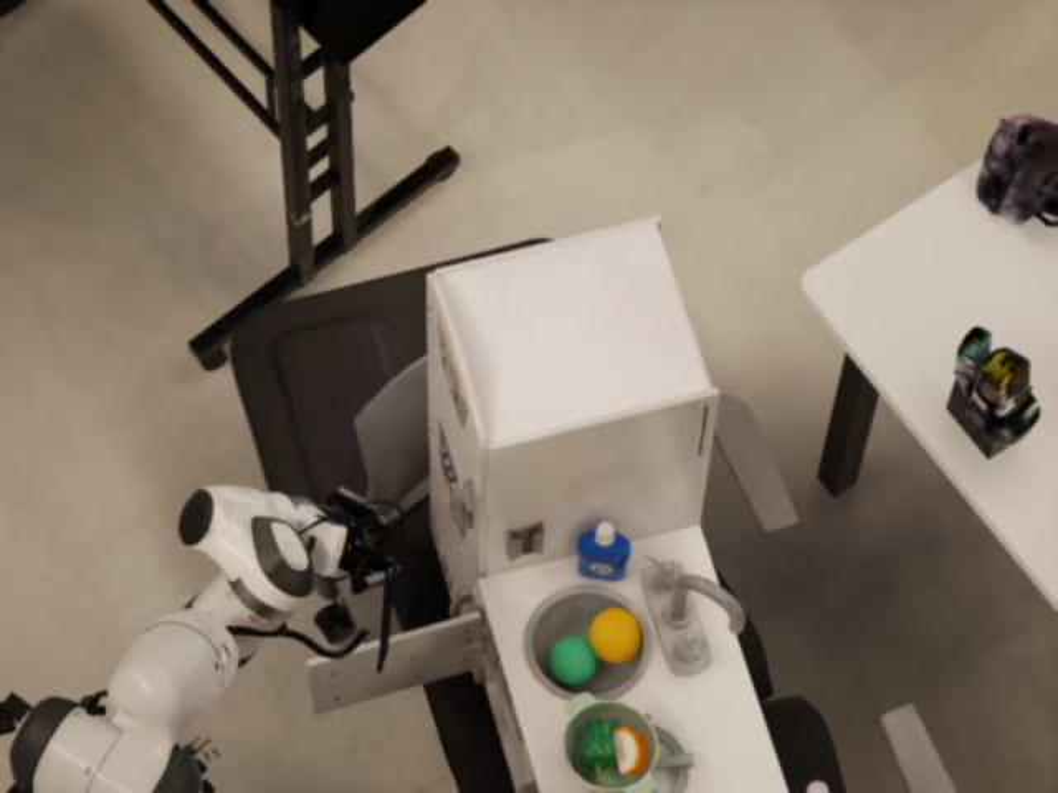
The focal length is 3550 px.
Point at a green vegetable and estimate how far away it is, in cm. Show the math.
Pixel: (592, 755)
Edge pixels: (592, 769), (606, 719)
Size in pixels = sqrt((606 - 592)^2 + (769 - 719)^2) = 52 px
Physical size ≈ 6.5 cm
Depth = focal length * physical size / size in pixels = 3550 * 6.5 / 52 = 443.8 cm
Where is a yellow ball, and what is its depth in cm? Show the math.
Pixel: (617, 636)
Edge pixels: (614, 607), (614, 662)
Size in pixels = 662 - 607 = 55 px
Physical size ≈ 7.0 cm
Depth = focal length * physical size / size in pixels = 3550 * 7.0 / 55 = 451.8 cm
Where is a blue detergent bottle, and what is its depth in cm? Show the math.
Pixel: (619, 555)
Edge pixels: (575, 551), (629, 559)
Size in pixels = sqrt((629 - 575)^2 + (559 - 551)^2) = 55 px
Physical size ≈ 7.0 cm
Depth = focal length * physical size / size in pixels = 3550 * 7.0 / 55 = 451.8 cm
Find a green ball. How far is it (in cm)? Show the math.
Pixel: (577, 661)
Edge pixels: (573, 636), (573, 685)
Size in pixels = 685 - 636 = 49 px
Physical size ≈ 6.3 cm
Depth = focal length * physical size / size in pixels = 3550 * 6.3 / 49 = 456.4 cm
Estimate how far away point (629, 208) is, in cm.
583.8
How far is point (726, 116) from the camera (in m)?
5.917
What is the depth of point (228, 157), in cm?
586.7
